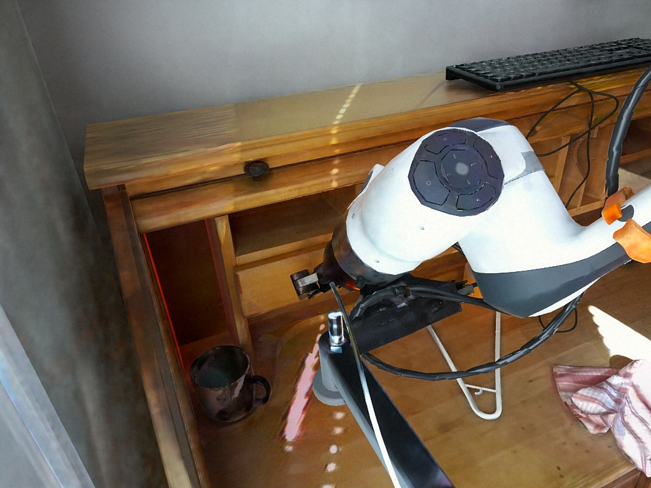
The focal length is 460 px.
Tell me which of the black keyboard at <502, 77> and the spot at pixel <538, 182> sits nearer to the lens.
That would be the spot at pixel <538, 182>.
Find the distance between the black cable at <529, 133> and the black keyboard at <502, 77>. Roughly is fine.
That's roughly 4 inches.
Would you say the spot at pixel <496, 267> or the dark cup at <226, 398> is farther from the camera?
The dark cup at <226, 398> is the farther one.
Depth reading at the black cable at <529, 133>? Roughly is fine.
The camera is 27 inches from the black cable at <529, 133>.
